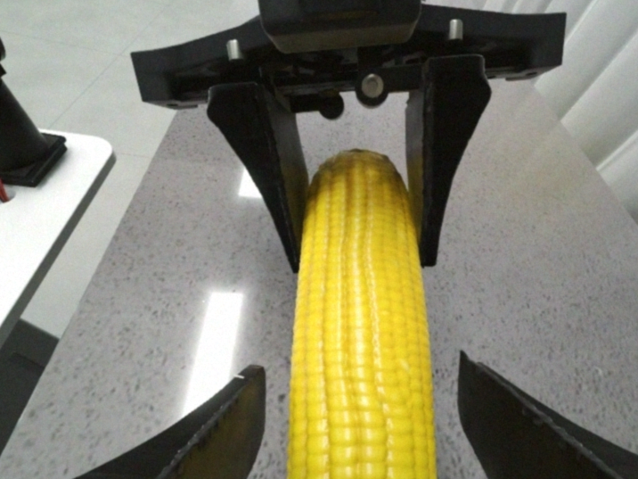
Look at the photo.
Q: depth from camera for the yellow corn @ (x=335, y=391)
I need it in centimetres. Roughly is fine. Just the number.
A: 7
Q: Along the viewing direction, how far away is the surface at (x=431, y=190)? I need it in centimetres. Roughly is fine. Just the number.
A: 10
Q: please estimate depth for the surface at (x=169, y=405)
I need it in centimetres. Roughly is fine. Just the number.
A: 19
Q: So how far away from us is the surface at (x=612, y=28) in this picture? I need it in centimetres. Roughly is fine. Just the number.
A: 43
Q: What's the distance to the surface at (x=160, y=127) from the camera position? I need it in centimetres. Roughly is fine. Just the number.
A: 159
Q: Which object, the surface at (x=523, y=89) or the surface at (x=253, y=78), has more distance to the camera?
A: surface at (x=523, y=89)
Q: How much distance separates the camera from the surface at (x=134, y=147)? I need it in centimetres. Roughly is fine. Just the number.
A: 148
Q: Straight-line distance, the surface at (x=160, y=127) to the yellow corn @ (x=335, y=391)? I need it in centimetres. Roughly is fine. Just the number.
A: 179
